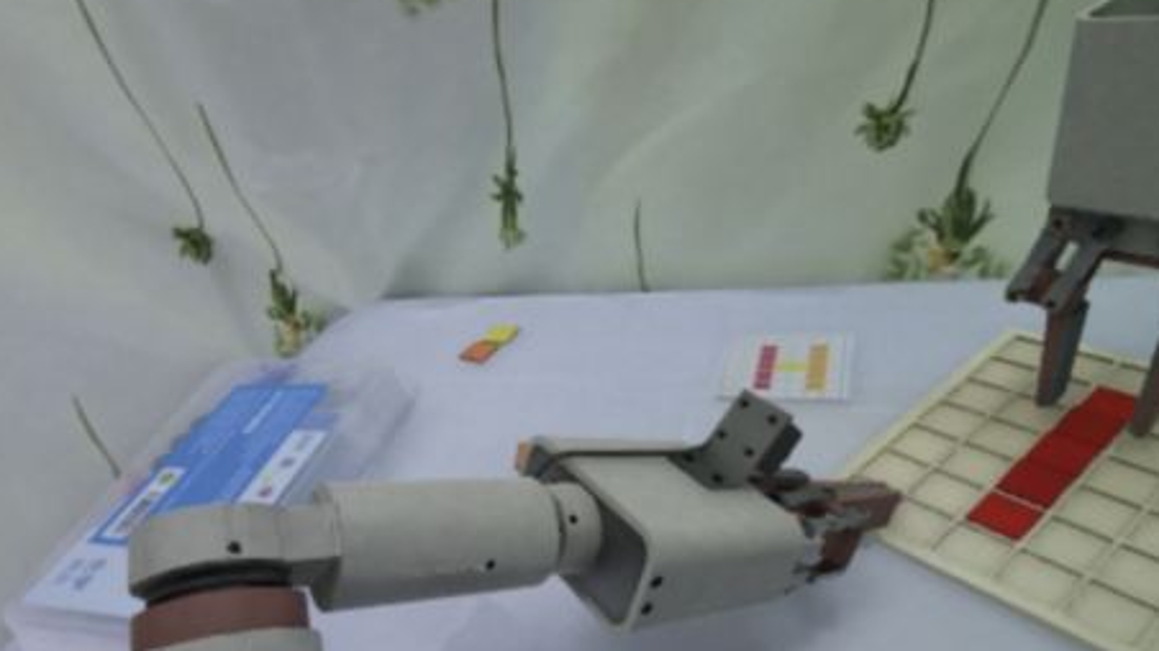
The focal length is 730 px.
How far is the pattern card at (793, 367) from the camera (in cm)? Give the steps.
True size ≈ 8.2 cm
Edge pixels: (726, 367), (850, 367)
Size in pixels = 850 − 726 = 124 px
Depth = focal length × true size ÷ size in pixels = 730 × 8.2 ÷ 124 = 48.3 cm
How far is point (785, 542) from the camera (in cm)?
27.7
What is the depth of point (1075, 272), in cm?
36.0
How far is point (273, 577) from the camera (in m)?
0.20
